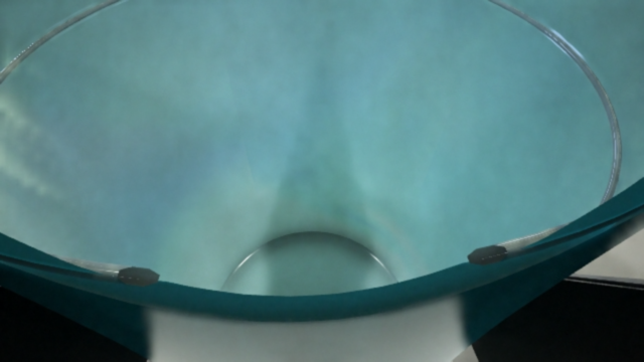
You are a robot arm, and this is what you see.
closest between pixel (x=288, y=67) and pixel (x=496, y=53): Pixel (x=496, y=53).
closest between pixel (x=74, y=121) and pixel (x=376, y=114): Pixel (x=74, y=121).
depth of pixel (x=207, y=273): 4 inches.
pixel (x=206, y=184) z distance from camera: 4 inches.
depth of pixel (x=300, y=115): 4 inches.
